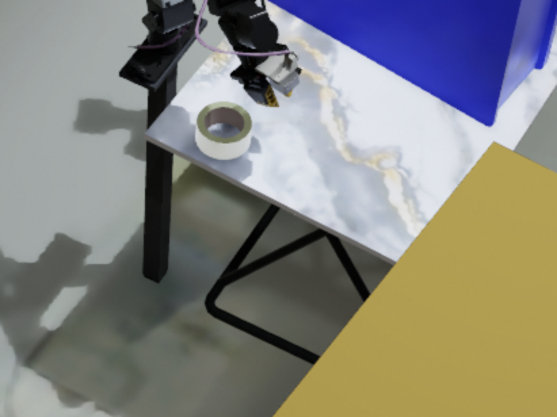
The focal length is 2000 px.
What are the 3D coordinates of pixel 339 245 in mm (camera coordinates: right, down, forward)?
(128, 78, 4212)

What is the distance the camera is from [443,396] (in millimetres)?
2421

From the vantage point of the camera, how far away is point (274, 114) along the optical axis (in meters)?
3.88

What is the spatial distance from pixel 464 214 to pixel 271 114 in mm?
1336

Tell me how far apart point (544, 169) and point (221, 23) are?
3.617 ft

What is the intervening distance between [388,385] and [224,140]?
1407mm

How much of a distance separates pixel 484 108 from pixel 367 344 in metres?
1.48

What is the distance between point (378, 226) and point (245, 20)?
1.573ft

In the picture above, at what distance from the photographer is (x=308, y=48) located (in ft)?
13.10

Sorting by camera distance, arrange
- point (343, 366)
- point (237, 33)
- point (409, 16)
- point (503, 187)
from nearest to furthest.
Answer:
point (343, 366) → point (503, 187) → point (237, 33) → point (409, 16)

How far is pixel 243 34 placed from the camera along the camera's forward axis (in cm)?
354.4

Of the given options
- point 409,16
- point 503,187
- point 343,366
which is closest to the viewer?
point 343,366

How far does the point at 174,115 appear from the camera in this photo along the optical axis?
12.661 feet

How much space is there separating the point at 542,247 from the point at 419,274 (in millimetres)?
170

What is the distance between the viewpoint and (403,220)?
3.74m

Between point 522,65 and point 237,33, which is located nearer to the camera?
point 237,33

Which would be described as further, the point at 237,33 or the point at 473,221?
the point at 237,33

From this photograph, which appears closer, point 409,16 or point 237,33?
point 237,33

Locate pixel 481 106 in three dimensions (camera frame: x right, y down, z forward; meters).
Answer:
(0.393, -0.198, 3.863)

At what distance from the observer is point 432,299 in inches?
98.43

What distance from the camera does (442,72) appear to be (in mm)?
3867

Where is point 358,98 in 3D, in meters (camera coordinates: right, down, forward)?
(0.156, -0.216, 3.919)

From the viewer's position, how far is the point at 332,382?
2.42 m
